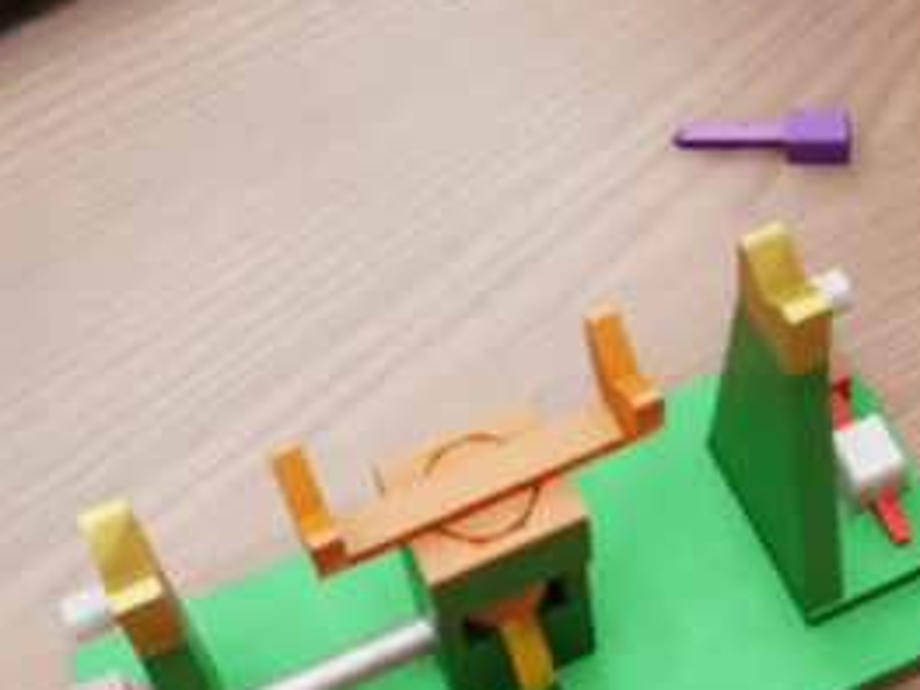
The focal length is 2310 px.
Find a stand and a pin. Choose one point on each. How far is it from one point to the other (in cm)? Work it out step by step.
Stand: at (844, 558), depth ≈ 68.3 cm
Pin: at (827, 134), depth ≈ 77.5 cm
Offset in the image plane ≈ 13.2 cm
Depth offset = 77.5 - 68.3 = 9.2 cm
Straight-line distance = √(offset in the image plane² + depth offset²) = √(13.2² + 9.2²) = 16.1 cm
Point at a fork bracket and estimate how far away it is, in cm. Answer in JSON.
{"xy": [470, 495], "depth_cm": 58.2}
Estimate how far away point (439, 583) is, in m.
0.58
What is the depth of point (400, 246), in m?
0.77
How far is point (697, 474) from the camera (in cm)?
70.7
